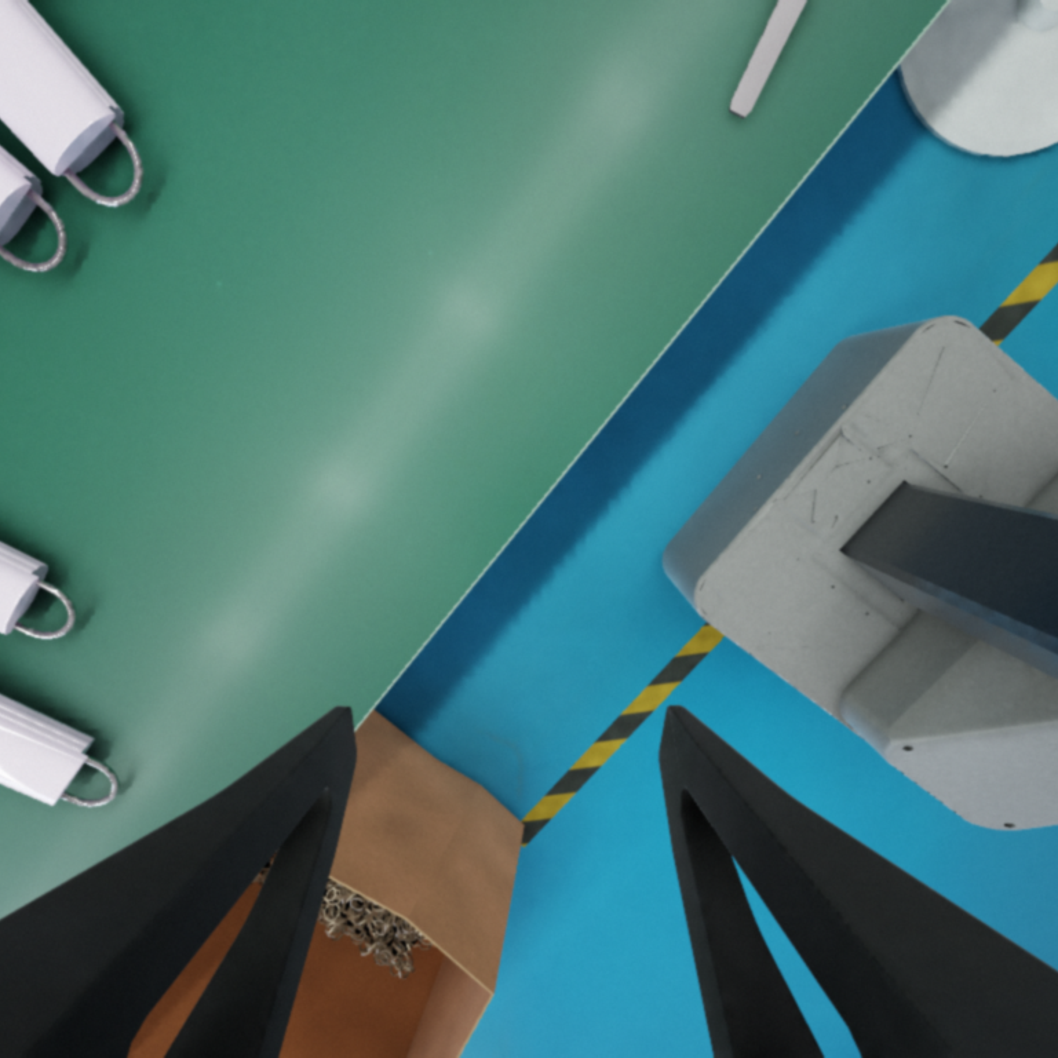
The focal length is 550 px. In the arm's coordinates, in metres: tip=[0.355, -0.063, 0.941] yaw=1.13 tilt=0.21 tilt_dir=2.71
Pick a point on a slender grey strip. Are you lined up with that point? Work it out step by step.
Slender grey strip: at (758, 77)
Where the gripper would land: (523, 441)
Error right in the image ≈ 0.093 m
Error up in the image ≈ 0.197 m
Image right, in the arm's axes = (cos(yaw), sin(yaw)) = (cos(1.13), sin(1.13)) = (0.427, 0.904)
Image up, in the arm's axes = (-sin(yaw), cos(yaw)) = (-0.904, 0.427)
Move = error right * image right + error up * image up = 0.093 * (0.427, 0.904) + 0.197 * (-0.904, 0.427) = (-0.138, 0.168) m
Target = tip + move = (0.355, -0.063) + (-0.138, 0.168) = (0.217, 0.105) m
Distance to move = sqrt((-0.138)^2 + 0.168^2) = 0.217 m
Lined up (within 0.02 m)? 0.217 >= 0.02, so no
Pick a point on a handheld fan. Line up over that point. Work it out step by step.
Handheld fan: at (40, 763)
Where the gripper would land: (523, 441)
Error right in the image ≈ -0.241 m
Error up in the image ≈ -0.124 m
Image right, in the arm's axes = (cos(yaw), sin(yaw)) = (cos(1.13), sin(1.13)) = (0.427, 0.904)
Image up, in the arm's axes = (-sin(yaw), cos(yaw)) = (-0.904, 0.427)
Move = error right * image right + error up * image up = -0.241 * (0.427, 0.904) + (-0.124) * (-0.904, 0.427) = (0.009, -0.271) m
Target = tip + move = (0.355, -0.063) + (0.009, -0.271) = (0.364, -0.334) m
Distance to move = sqrt(0.009^2 + (-0.271)^2) = 0.271 m
Lined up before moving (within 0.02 m)? 0.271 >= 0.02, so no
